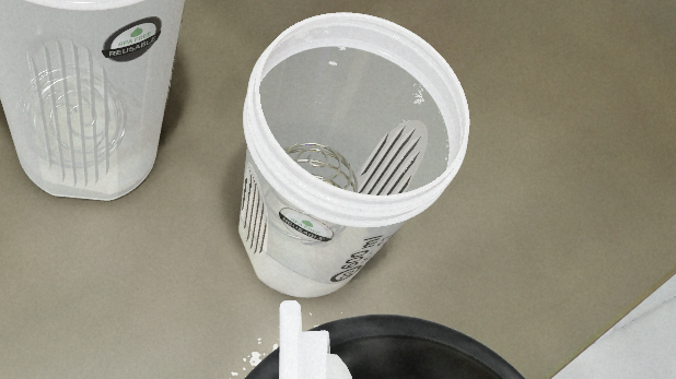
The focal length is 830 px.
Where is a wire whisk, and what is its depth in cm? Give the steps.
Location: (342, 161)
Endpoints: (289, 145), (357, 179)
Span in pixels = √((357 - 289)² + (179 - 145)²) = 76 px
Actual span ≈ 3.9 cm
Distance from the camera = focal length · actual span / span in pixels = 830 · 3.9 / 76 = 42.6 cm
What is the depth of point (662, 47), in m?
0.582
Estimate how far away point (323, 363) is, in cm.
11.6
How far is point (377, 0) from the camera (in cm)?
53.5
